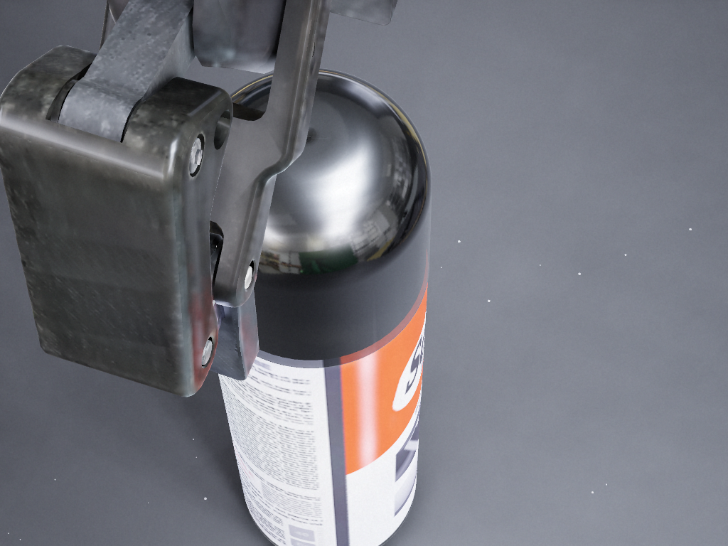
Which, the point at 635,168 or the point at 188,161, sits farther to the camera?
the point at 635,168

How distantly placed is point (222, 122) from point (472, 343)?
27.8 centimetres

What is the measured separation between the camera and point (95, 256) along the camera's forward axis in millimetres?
218

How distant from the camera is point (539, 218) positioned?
51.0 cm

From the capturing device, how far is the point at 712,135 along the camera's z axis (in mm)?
526

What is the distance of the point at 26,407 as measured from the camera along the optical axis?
478mm

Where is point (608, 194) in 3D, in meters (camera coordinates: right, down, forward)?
(0.083, -0.027, 0.515)

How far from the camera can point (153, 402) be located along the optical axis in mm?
478

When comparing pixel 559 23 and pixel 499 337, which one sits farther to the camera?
pixel 559 23

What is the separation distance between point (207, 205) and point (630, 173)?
322 millimetres

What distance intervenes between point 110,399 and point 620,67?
0.702 ft

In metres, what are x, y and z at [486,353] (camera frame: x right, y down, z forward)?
(0.039, 0.026, 0.486)

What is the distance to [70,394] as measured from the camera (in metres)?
0.48

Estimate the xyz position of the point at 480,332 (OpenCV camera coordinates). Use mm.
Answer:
(38, 19, 489)

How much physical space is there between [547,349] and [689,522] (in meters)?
0.07

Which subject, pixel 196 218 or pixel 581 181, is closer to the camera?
pixel 196 218

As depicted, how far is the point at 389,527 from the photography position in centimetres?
44.5

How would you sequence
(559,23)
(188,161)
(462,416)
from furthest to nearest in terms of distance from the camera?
(559,23) → (462,416) → (188,161)

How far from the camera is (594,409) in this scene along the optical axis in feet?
1.56

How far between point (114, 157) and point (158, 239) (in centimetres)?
1.5

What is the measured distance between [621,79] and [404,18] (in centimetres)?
8.1

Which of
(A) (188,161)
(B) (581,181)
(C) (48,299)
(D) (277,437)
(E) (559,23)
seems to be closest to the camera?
(A) (188,161)

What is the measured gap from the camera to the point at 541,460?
1.534ft
